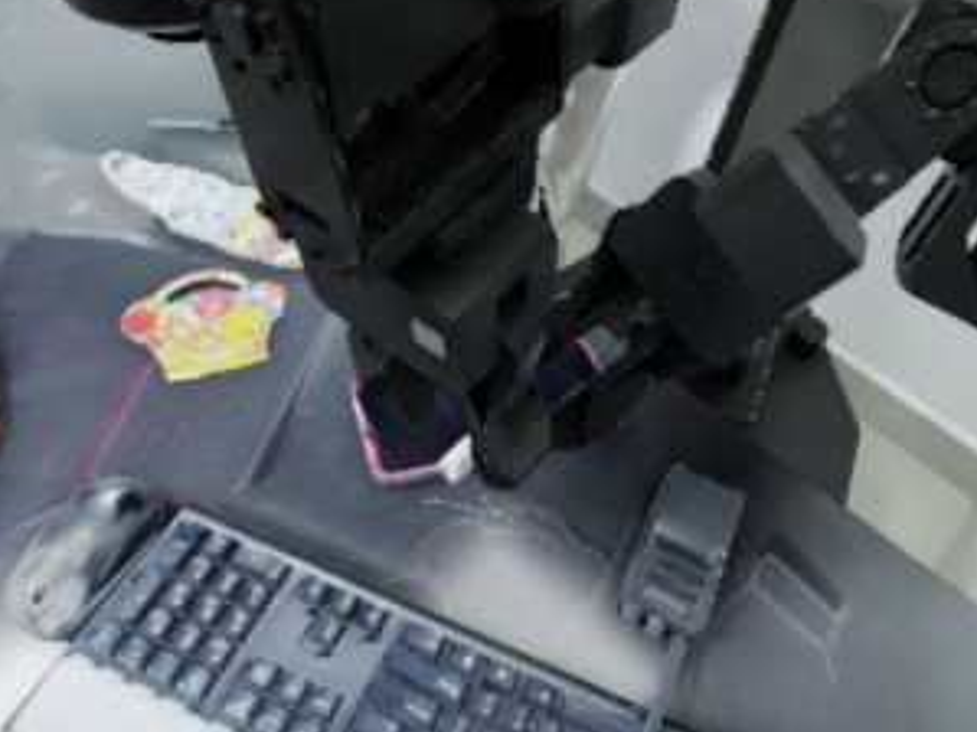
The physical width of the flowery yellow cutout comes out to 110 millimetres.
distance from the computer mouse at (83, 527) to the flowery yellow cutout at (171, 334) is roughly 162 millimetres
